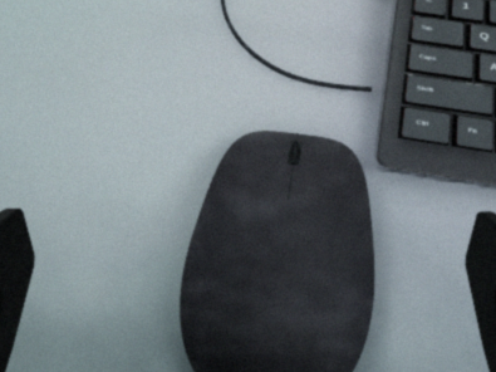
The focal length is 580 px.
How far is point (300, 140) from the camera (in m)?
0.244
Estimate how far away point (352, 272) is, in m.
0.190
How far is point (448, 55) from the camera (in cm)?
27.0
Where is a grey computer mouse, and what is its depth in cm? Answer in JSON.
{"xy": [309, 231], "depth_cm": 19.4}
